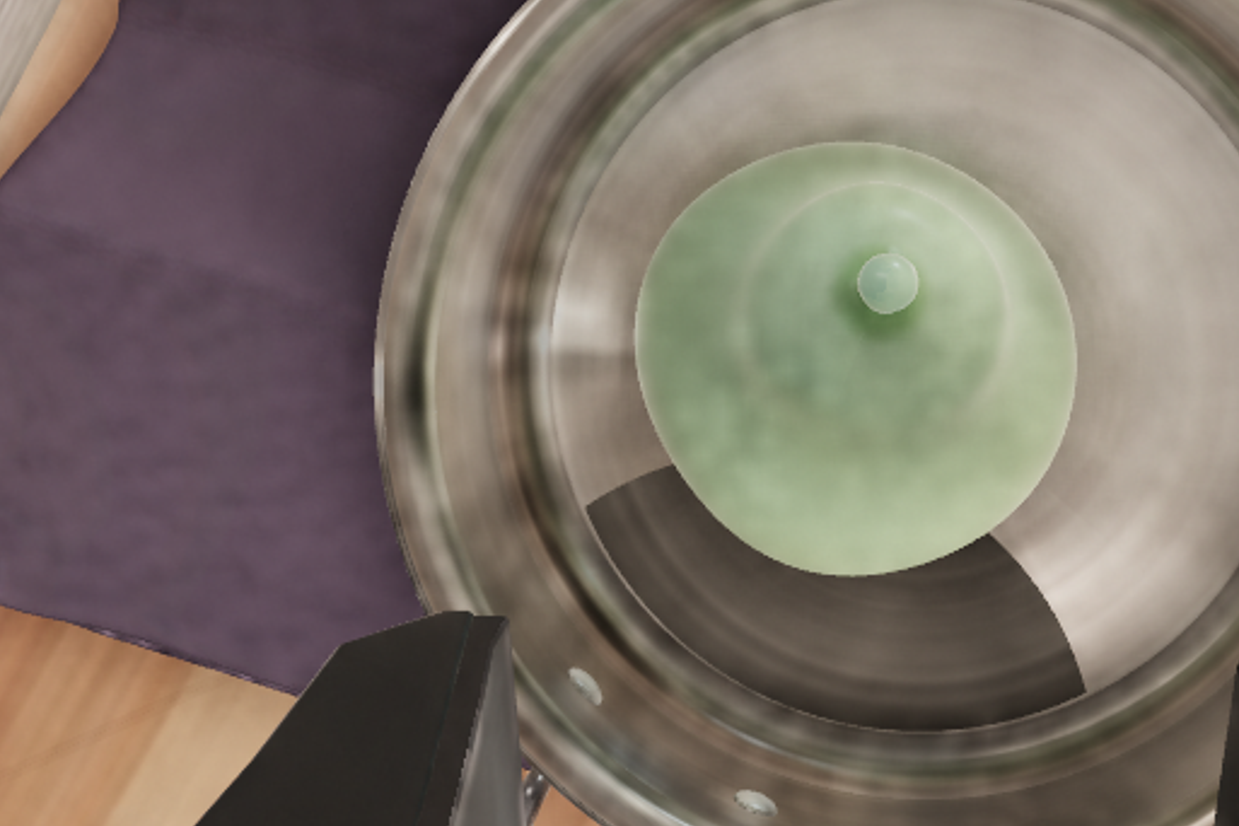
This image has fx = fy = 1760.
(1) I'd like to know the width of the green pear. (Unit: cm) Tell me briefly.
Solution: Approximately 3.9 centimetres.
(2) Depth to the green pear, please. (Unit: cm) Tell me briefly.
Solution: Around 14.0 centimetres.
